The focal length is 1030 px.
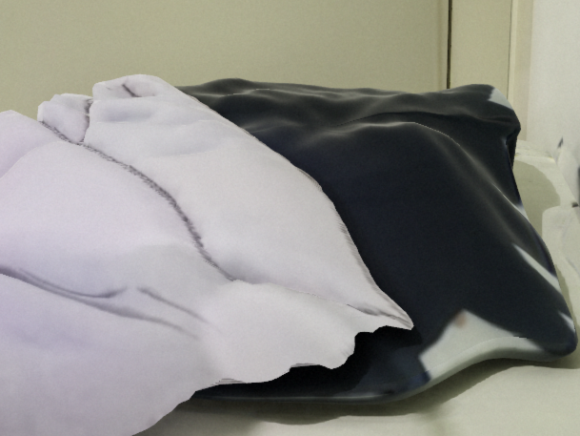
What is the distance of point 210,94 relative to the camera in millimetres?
672

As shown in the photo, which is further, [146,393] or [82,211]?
[82,211]

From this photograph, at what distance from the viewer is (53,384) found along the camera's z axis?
0.410 meters

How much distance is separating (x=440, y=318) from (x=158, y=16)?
1.114 metres

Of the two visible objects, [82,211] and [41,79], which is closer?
[82,211]

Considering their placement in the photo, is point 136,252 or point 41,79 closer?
point 136,252

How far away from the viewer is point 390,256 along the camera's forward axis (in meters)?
0.462

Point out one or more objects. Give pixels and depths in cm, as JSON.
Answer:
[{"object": "pale lavender garment", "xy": [25, 307], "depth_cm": 43.6}]

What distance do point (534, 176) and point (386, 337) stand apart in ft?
1.030

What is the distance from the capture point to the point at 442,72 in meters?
1.595

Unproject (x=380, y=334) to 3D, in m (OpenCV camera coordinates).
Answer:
(0.038, 0.049, 0.434)

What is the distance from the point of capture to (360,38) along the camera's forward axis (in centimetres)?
155.1

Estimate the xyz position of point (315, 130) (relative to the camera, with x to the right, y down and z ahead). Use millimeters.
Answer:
(14, -49, 577)

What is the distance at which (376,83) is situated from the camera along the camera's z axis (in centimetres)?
158.0

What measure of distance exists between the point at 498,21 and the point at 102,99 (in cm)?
110.3

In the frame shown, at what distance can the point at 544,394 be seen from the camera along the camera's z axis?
0.440 metres

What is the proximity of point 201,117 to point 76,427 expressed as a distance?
192 millimetres

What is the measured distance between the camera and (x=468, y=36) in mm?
1587
